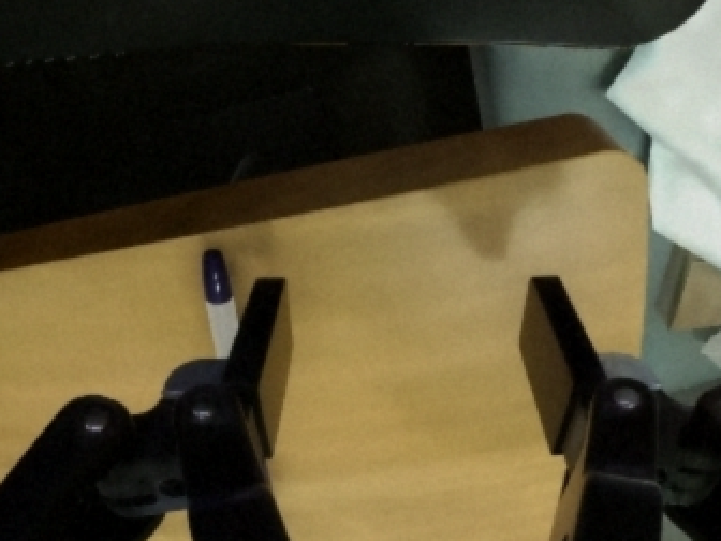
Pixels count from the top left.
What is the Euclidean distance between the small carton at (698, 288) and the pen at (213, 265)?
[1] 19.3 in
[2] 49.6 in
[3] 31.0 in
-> 1
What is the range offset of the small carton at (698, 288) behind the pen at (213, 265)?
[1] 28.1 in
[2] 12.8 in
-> 2
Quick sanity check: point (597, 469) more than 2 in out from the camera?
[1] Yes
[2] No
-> 1
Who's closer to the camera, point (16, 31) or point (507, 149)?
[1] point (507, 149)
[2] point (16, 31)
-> 2
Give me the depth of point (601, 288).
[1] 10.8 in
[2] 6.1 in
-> 2
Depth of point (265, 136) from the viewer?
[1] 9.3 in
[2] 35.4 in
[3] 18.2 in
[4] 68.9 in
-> 2
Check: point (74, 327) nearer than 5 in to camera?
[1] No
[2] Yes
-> 1
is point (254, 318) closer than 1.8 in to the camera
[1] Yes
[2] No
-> 2
